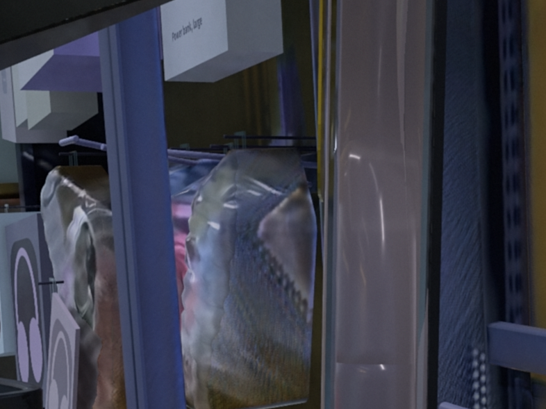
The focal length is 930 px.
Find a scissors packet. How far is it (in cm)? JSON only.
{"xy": [376, 207], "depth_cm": 9.9}
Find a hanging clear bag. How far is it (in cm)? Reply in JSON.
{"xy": [255, 344], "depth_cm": 72.3}
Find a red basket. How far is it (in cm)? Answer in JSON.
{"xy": [14, 398], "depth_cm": 61.1}
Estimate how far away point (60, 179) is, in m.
0.878
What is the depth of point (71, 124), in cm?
107.5
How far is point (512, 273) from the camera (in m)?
0.703
